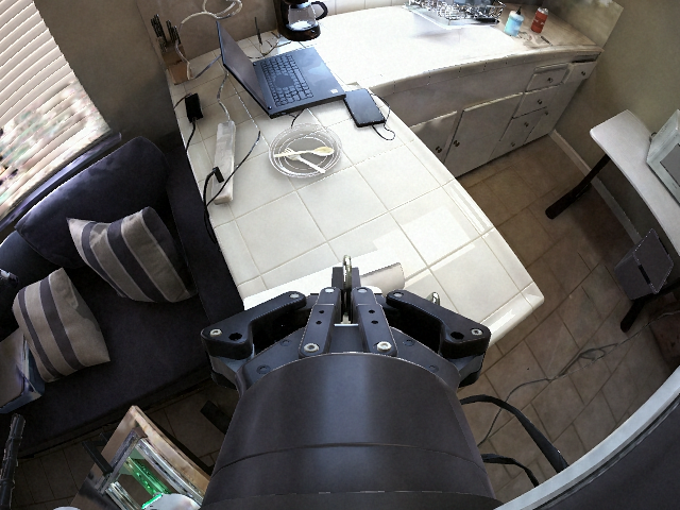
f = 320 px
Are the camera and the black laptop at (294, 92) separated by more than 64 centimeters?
Yes.

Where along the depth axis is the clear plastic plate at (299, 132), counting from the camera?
78.3 centimeters.

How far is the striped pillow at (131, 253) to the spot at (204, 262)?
25.7 centimeters.

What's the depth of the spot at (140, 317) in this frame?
108.7 centimeters.

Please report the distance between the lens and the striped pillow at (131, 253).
85.8 centimeters.

